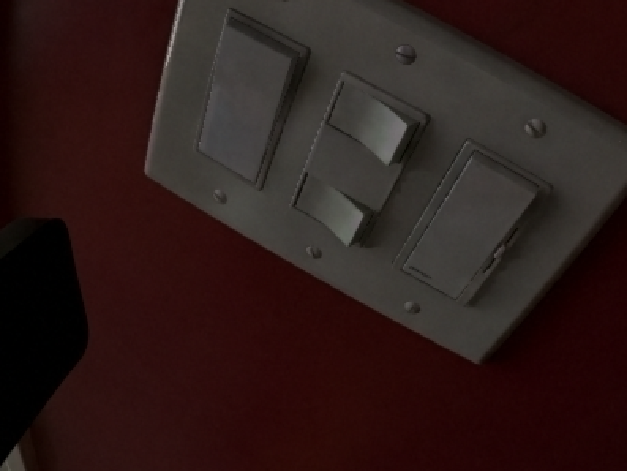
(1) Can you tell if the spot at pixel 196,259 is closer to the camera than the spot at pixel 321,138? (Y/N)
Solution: N
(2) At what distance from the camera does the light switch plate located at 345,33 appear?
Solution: Approximately 191 millimetres.
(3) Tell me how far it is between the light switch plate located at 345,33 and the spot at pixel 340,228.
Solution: Approximately 75 millimetres.
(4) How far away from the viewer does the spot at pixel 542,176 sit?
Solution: About 191 millimetres.
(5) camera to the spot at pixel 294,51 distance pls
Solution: Close to 202 millimetres.
